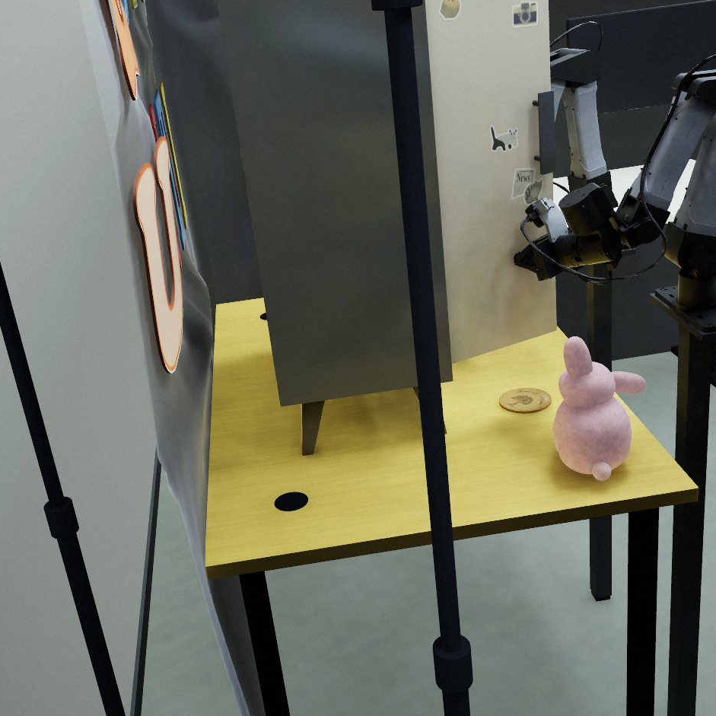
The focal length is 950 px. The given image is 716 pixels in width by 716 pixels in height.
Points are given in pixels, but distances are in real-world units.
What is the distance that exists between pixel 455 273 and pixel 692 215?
404 mm

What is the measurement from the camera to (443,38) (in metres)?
1.524

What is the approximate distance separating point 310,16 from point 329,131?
176mm

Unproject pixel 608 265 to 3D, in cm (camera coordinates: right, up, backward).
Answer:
(41.8, 15.4, -158.5)

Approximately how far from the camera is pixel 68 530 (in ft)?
3.763

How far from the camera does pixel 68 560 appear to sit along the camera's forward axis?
1.166 m

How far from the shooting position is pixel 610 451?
1548 millimetres

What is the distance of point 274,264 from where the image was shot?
1.597m

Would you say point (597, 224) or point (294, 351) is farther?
point (294, 351)

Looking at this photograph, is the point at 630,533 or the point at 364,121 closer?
the point at 364,121

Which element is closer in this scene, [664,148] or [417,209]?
[417,209]

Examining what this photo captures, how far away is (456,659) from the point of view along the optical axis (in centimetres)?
83.3

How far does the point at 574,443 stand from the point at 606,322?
660 mm

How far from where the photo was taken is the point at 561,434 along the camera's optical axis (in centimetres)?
156.7

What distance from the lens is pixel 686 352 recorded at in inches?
65.99

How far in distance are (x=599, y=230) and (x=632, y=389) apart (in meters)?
0.273

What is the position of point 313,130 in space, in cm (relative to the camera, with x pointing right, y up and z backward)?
(-7.1, 36.5, -151.8)
